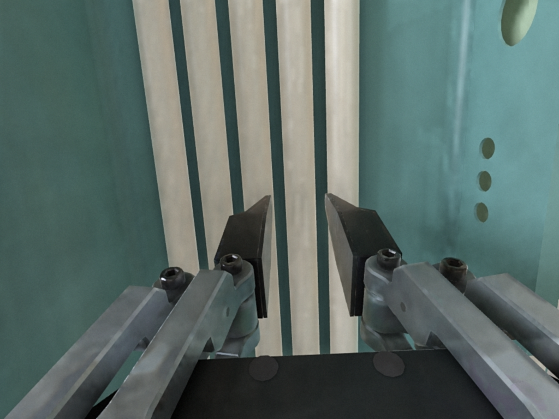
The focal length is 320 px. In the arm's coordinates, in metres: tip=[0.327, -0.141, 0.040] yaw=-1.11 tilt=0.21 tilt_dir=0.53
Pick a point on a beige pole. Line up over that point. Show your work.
Beige pole: pixel (159, 28)
Where the gripper would land: (297, 192)
Gap right in the image ≈ -0.060 m
Gap up in the image ≈ 0.078 m
Image right, in the arm's axes = (cos(yaw), sin(yaw)) = (cos(-1.11), sin(-1.11)) = (0.445, -0.896)
Image up, in the arm's axes = (-sin(yaw), cos(yaw)) = (0.896, 0.445)
Move = gap right × image right + gap up × image up = -0.060 × (0.445, -0.896) + 0.078 × (0.896, 0.445) = (0.043, 0.088) m
Target = tip + move = (0.327, -0.141) + (0.043, 0.088) = (0.370, -0.053) m
Length of the move = √(0.043² + 0.088²) = 0.098 m
Lined up to begin with (within 0.02 m)? 0.098 ≥ 0.02, so no
